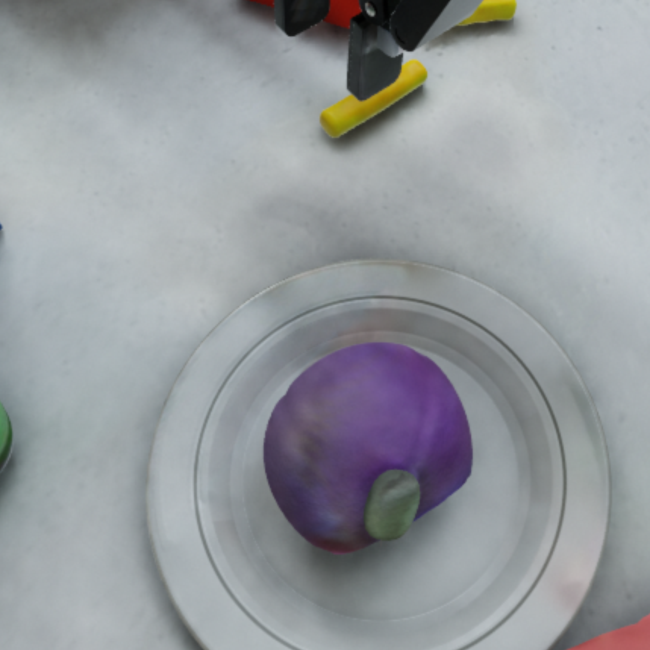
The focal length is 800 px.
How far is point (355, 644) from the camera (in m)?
0.259
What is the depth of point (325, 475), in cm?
23.3
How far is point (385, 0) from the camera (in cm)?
25.0
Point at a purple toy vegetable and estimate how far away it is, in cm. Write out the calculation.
Position in the image: (403, 415)
Edge pixels: (282, 512), (446, 375)
Span in pixels = √((446 - 282)² + (512 - 375)²) = 214 px
Real span ≈ 6.5 cm
Depth = focal length × real span / span in pixels = 800 × 6.5 / 214 = 24.3 cm
